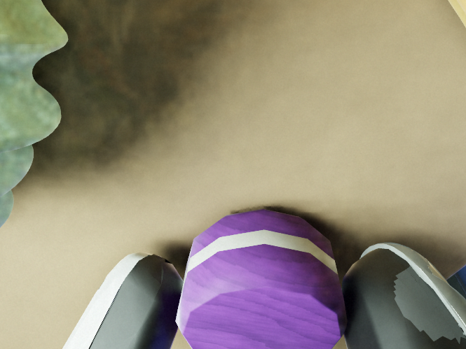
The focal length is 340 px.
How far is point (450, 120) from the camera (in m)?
0.07
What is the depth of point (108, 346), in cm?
7.4
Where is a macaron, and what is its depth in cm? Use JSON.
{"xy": [263, 260], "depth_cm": 6.9}
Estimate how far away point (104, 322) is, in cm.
7.6
